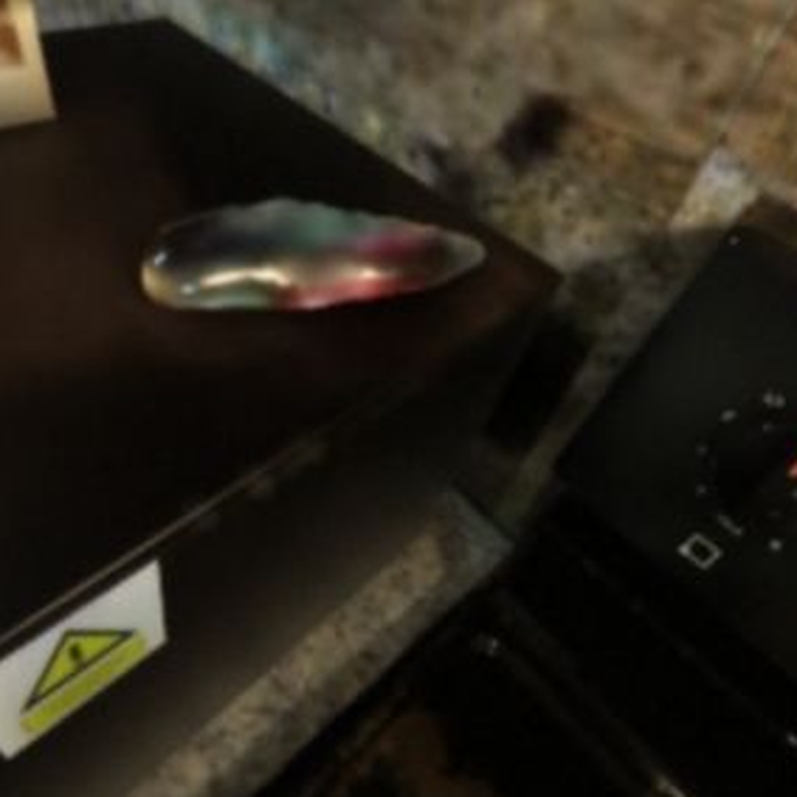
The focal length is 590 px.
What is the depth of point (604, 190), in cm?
34.4
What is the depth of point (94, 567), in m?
0.170
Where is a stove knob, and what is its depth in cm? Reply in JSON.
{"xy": [753, 468], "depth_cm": 23.4}
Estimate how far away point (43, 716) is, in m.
0.195
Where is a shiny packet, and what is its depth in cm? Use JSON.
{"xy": [311, 260], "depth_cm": 25.2}
